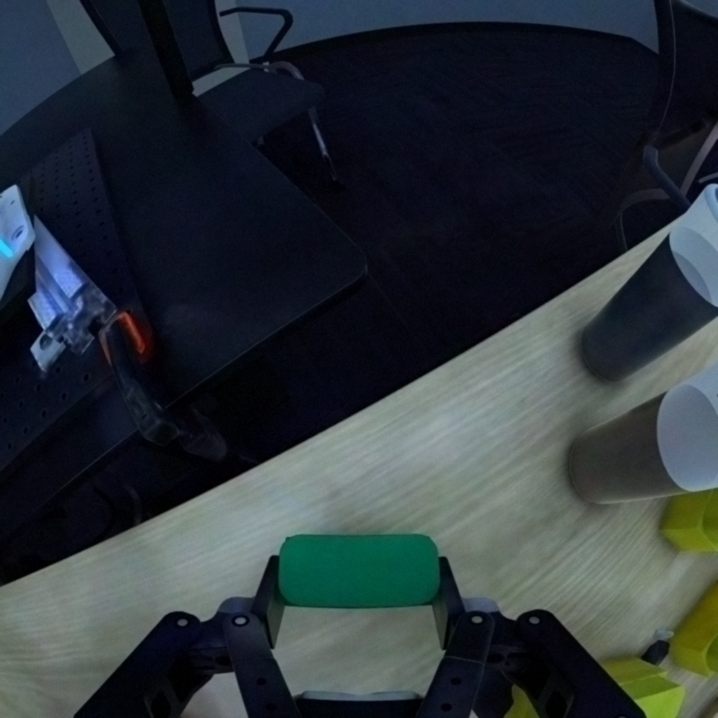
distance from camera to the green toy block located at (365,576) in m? Roughly 0.119 metres.
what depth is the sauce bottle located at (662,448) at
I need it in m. About 0.110 metres from the camera.
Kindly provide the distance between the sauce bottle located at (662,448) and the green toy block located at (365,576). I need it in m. About 0.127 metres apart.
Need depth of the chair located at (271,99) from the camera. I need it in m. 0.857 metres, roughly.
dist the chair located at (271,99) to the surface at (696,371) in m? They're about 1.121 metres apart.
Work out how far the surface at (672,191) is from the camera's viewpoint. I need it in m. Roughly 0.386 metres.
